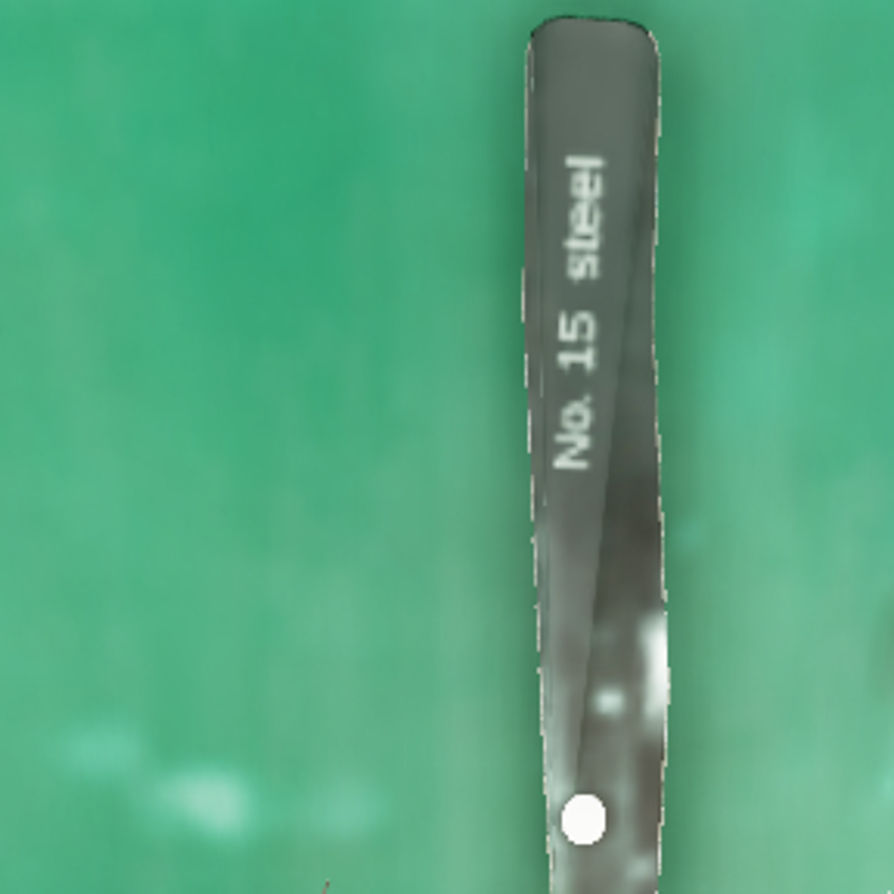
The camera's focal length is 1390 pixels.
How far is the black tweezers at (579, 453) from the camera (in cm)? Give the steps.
Actual span ~ 1.1 cm
Edges: (531, 454), (658, 452)
Span in pixels = sqrt((658 - 531)**2 + (454 - 452)**2) = 127 px
Distance from the camera = focal length * actual span / span in pixels = 1390 * 1.1 / 127 = 12.0 cm
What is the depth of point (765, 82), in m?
0.114
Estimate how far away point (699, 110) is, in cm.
11.5
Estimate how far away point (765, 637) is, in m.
0.136
